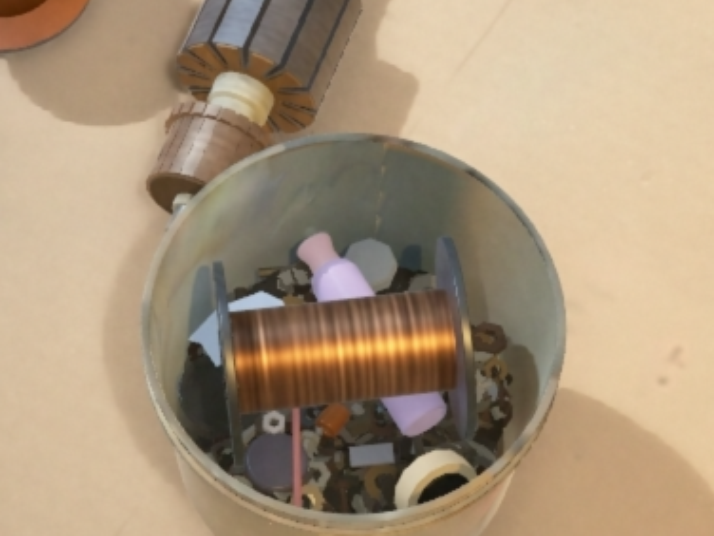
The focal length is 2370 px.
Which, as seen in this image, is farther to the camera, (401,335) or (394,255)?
(394,255)

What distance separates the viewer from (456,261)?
0.621m

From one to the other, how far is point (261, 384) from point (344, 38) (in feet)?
0.478

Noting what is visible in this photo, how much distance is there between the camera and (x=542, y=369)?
0.639m

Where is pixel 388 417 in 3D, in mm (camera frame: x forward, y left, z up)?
(660, -9, -41)

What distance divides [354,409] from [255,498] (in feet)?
0.228

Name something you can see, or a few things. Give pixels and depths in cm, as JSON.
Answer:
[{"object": "copper wire spool", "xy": [281, 348], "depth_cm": 62.3}, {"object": "grey motor rotor", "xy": [247, 40], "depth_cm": 70.6}]

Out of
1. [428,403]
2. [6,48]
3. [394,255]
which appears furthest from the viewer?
[6,48]

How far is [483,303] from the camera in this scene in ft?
2.237

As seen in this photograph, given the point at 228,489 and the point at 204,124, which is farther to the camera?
the point at 204,124

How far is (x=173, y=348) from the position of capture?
0.660 meters

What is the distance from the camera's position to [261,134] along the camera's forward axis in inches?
27.65

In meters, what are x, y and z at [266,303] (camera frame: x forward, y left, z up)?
(0.672, 0.025, -0.010)

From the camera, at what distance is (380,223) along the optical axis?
0.679 metres

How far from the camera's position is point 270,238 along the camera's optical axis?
67.7 centimetres

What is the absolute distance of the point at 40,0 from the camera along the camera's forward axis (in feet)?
2.476

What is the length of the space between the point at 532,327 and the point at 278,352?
7.5 cm
